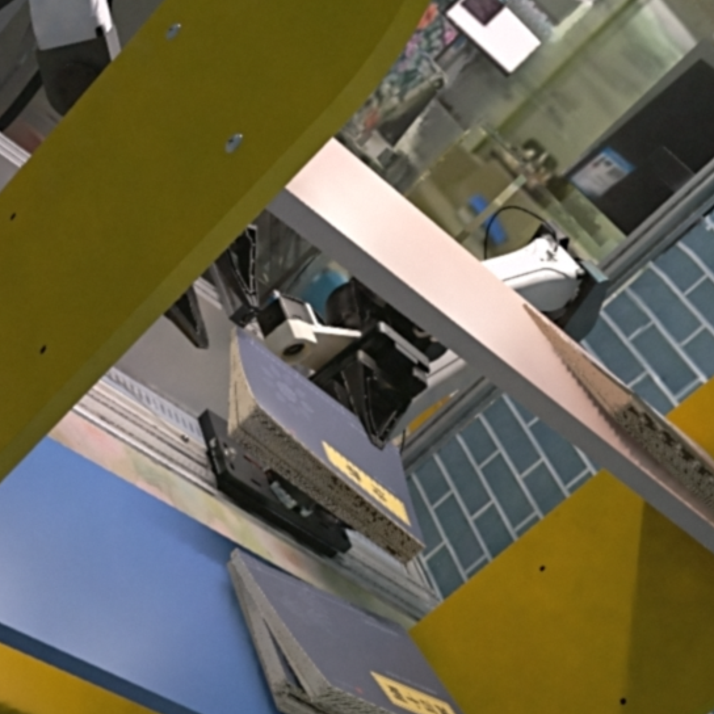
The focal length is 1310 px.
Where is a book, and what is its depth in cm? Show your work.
Pixel: (337, 478)
Opposite edges: (229, 379), (417, 521)
Size in pixels = √((417 - 229)² + (521 - 379)²) = 236 px
Actual size ≈ 18.9 cm
Depth = focal length × actual size / size in pixels = 1310 × 18.9 / 236 = 104.9 cm
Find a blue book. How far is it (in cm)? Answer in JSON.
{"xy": [282, 676], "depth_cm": 80.2}
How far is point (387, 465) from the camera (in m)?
1.059
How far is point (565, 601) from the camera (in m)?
0.942
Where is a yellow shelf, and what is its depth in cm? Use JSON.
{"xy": [5, 713], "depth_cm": 83.9}
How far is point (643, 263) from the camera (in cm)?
164.5
